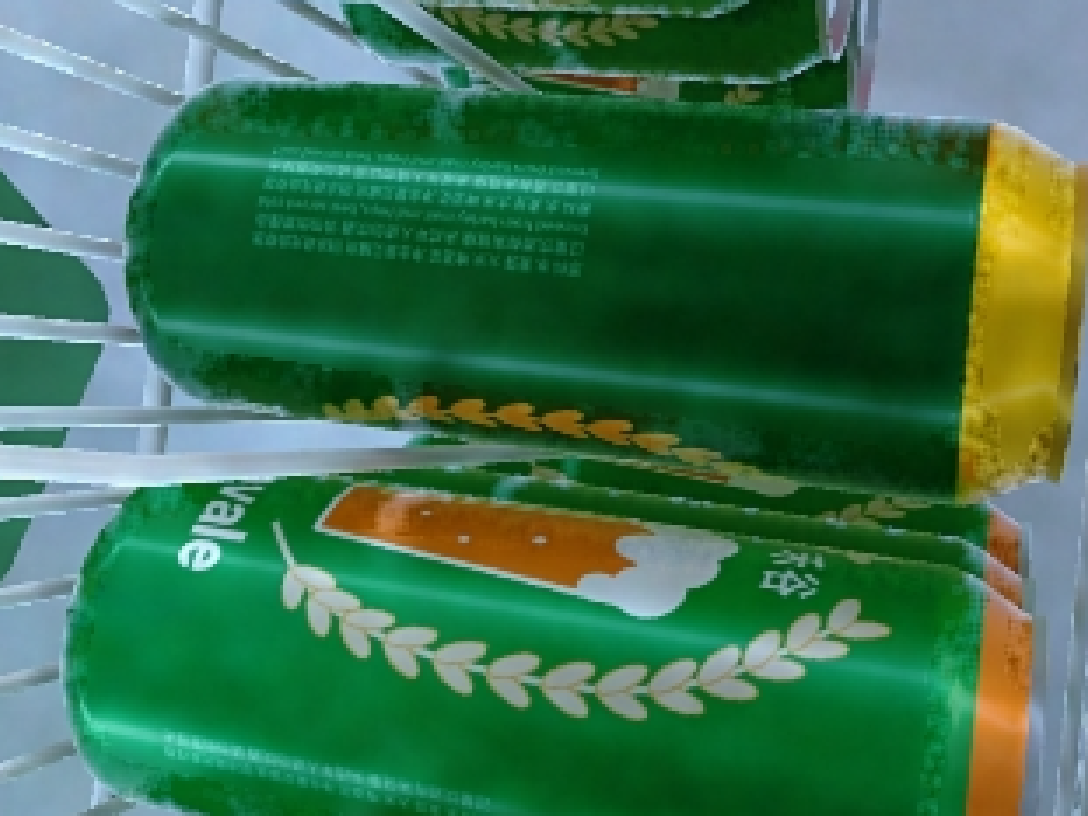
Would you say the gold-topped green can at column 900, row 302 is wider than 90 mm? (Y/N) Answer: N
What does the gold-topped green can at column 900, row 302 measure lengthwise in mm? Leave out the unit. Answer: 161
